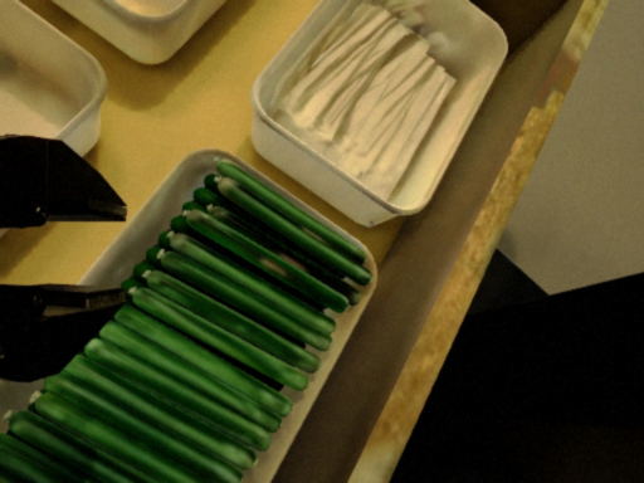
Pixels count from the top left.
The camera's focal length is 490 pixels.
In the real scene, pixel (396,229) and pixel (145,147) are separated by 221 mm, point to point.
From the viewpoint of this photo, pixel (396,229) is 434 mm away.
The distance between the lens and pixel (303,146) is 344 mm.
